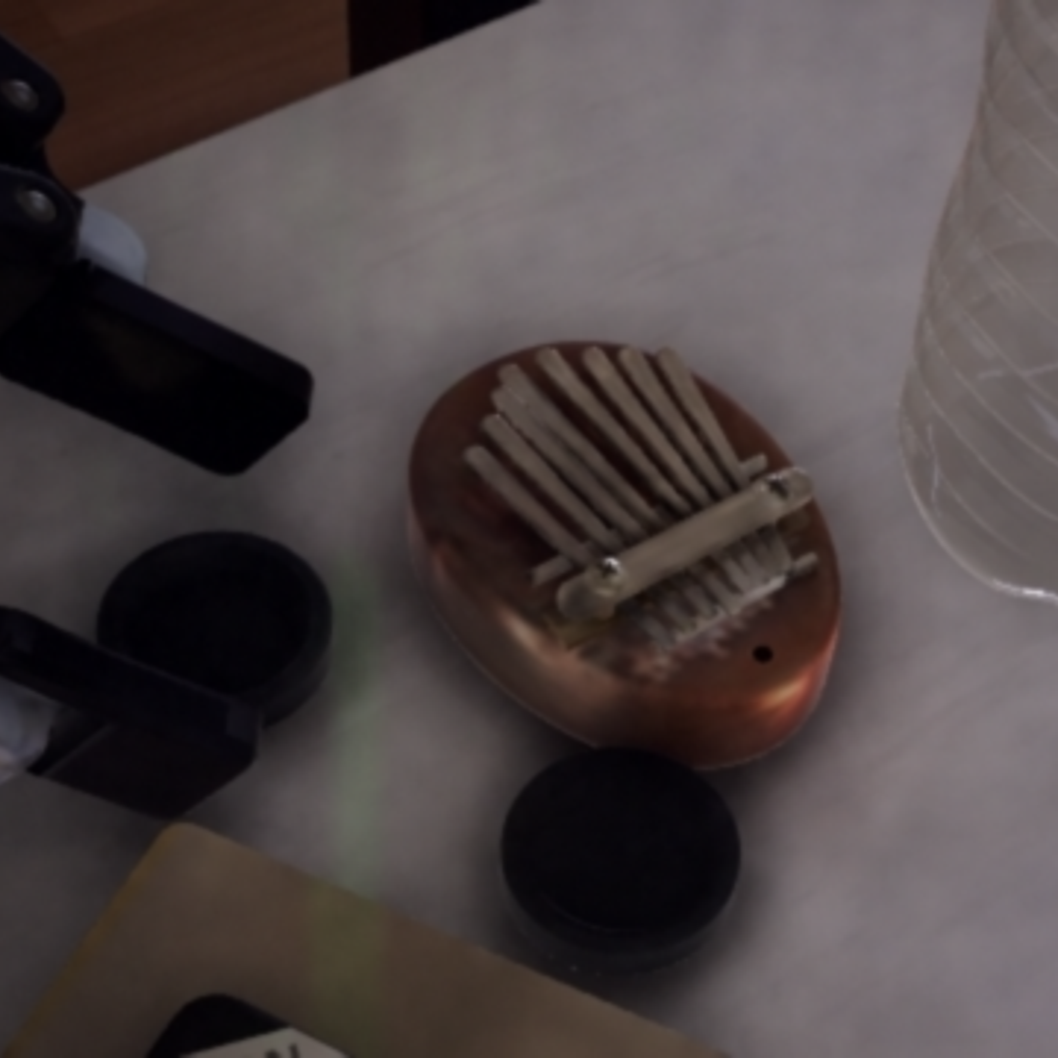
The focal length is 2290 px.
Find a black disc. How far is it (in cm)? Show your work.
Position in the image: (630, 897)
Edge pixels: (500, 861), (740, 861)
Span in pixels = 740 - 500 = 240 px
Real span ≈ 3.1 cm
Depth = focal length × real span / span in pixels = 2290 × 3.1 / 240 = 29.6 cm
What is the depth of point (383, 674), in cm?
32.2
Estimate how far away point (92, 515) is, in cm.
33.3
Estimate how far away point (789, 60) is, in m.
0.418
